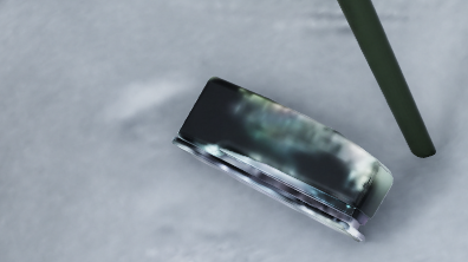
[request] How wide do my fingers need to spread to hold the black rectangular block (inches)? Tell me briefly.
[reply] Something like 2.4 inches.
